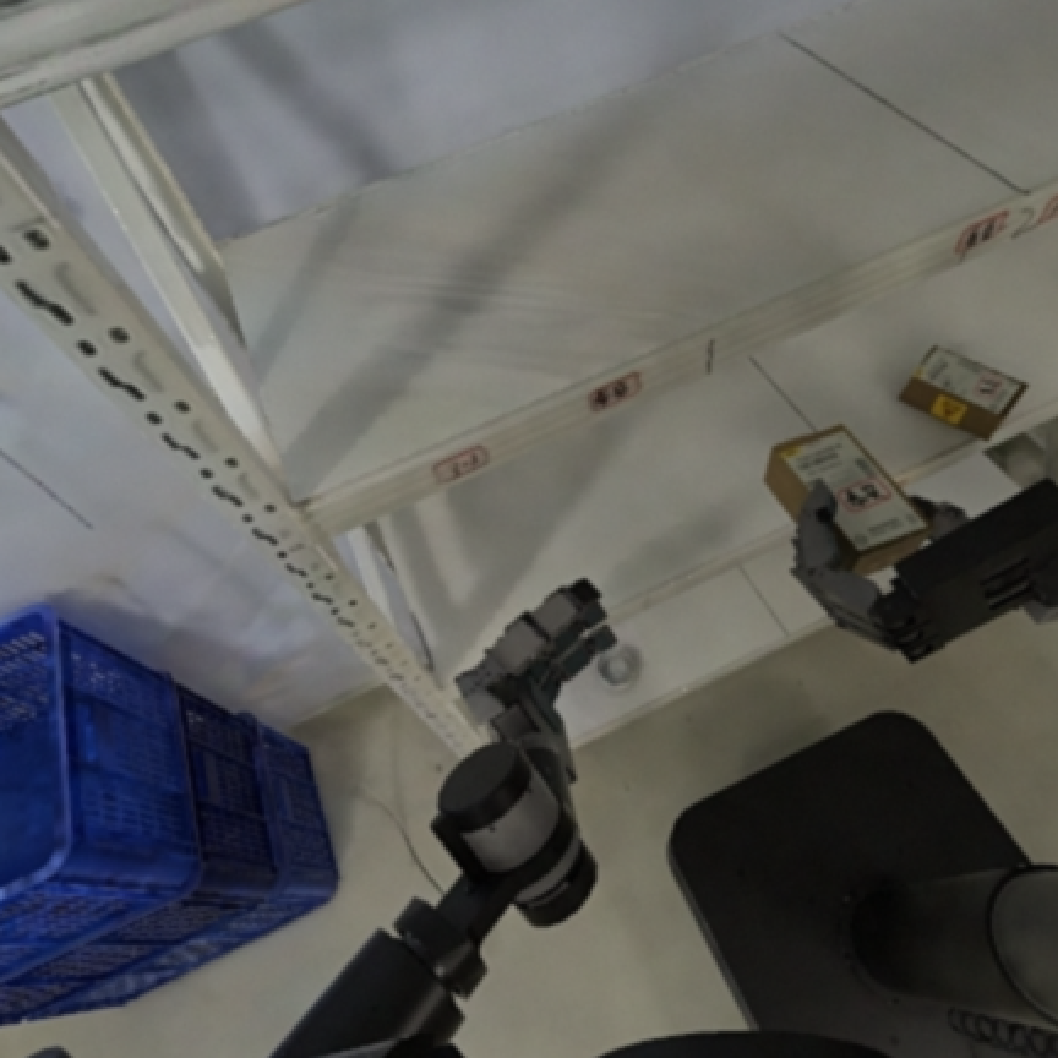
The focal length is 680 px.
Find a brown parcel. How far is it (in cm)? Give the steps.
Location: (958, 380)
Edges: (949, 423), (976, 362)
Size in the image = √((976 − 949)² + (423 − 362)²) = 67 px
Physical size ≈ 10.0 cm
Distance = focal length × physical size / size in the image = 680 × 10.0 / 67 = 101.5 cm
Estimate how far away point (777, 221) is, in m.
0.64
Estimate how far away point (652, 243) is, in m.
0.65
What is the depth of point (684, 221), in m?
0.66
